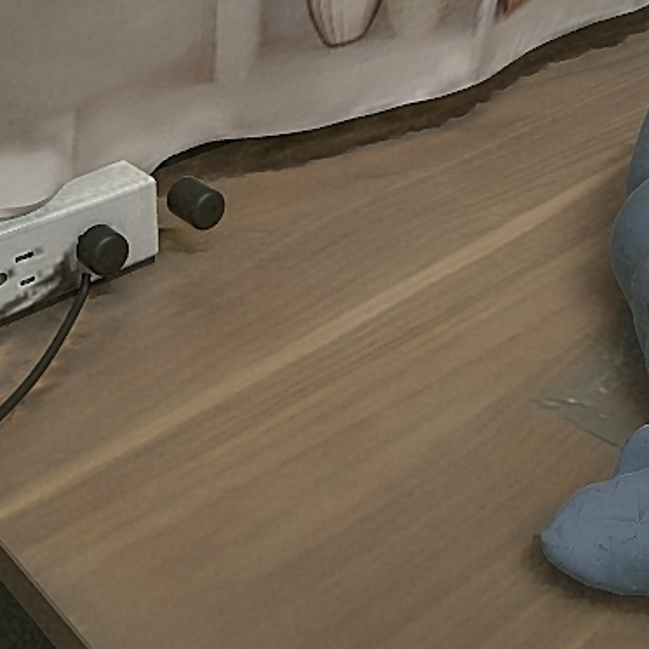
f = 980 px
[request] Distance from camera to the surface at [75, 554]: does it exceed 21 inches?
[A] Yes
[B] No
[reply] B
[request] Distance from camera to the surface at [481, 501]: does it exceed 9 inches?
[A] No
[B] Yes
[reply] B
[request] Distance from camera to the white power strip @ [13, 260]: does it exceed 30 inches?
[A] No
[B] Yes
[reply] A
[request] Distance from camera to the surface at [89, 411]: does it exceed 7 inches?
[A] No
[B] Yes
[reply] B
[request] Distance from camera to the surface at [314, 167]: does it exceed 31 inches?
[A] Yes
[B] No
[reply] B
[request] Distance from camera to the surface at [310, 176]: does it exceed 10 inches?
[A] No
[B] Yes
[reply] B
[request] Next, the distance between the white power strip @ [13, 260] and the surface at [606, 107].
[A] 3.8 inches
[B] 8.1 inches
[C] 17.5 inches
[D] 37.8 inches
[reply] C
[request] Quick one: depth of the surface at [606, 107]?
[A] 6.2 inches
[B] 16.5 inches
[C] 27.1 inches
[D] 10.1 inches
[reply] C
